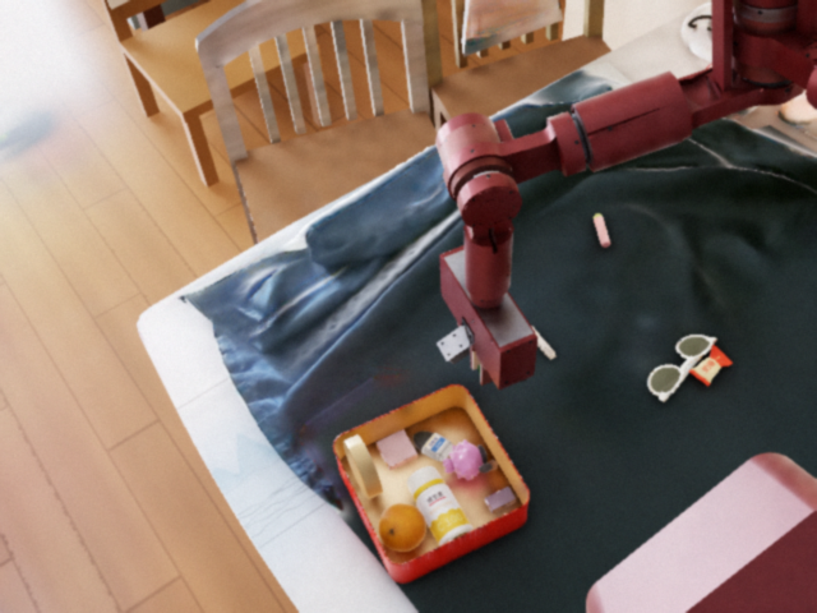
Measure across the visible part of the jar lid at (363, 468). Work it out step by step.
Actual span ≈ 7.1 cm
Edge pixels: (350, 438), (375, 495)
Apparent span = √((375 − 350)² + (495 − 438)²) = 62 px
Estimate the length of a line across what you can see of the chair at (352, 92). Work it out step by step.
Actual span ≈ 41.3 cm
Edge pixels: (220, 131), (426, 71)
Apparent span = √((426 − 220)² + (131 − 71)²) = 215 px
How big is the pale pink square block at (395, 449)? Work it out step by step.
Actual span ≈ 3.9 cm
Edge pixels: (382, 457), (410, 442)
Apparent span = √((410 − 382)² + (457 − 442)²) = 32 px
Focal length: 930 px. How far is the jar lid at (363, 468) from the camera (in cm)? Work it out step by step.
Depth = focal length × actual span / apparent span = 930 × 7.1 / 62 = 106.5 cm
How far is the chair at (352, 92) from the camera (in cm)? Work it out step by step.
Depth = focal length × actual span / apparent span = 930 × 41.3 / 215 = 178.6 cm
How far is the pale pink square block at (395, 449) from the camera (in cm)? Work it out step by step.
Depth = focal length × actual span / apparent span = 930 × 3.9 / 32 = 113.3 cm
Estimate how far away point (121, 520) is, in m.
1.863
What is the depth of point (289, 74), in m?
1.762
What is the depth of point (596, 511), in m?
1.073
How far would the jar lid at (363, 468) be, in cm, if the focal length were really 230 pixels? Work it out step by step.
Depth = focal length × actual span / apparent span = 230 × 7.1 / 62 = 26.3 cm
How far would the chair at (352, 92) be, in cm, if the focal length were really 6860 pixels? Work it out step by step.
Depth = focal length × actual span / apparent span = 6860 × 41.3 / 215 = 1317.8 cm
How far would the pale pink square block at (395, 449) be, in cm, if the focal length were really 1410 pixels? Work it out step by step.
Depth = focal length × actual span / apparent span = 1410 × 3.9 / 32 = 171.8 cm
